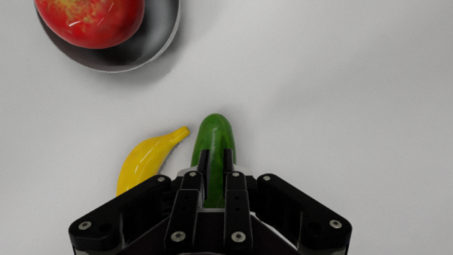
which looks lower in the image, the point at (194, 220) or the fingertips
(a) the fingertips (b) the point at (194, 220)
(b) the point at (194, 220)
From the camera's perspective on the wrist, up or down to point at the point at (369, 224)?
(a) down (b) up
(a) down
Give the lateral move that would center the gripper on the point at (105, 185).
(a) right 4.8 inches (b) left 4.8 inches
(b) left 4.8 inches
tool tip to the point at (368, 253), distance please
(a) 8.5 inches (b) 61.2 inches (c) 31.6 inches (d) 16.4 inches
(a) 8.5 inches
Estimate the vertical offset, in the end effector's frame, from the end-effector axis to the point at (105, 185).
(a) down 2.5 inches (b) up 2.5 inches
(a) down 2.5 inches
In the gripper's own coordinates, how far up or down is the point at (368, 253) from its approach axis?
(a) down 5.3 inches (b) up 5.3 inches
(a) down 5.3 inches
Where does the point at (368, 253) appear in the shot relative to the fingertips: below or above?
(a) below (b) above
(a) below
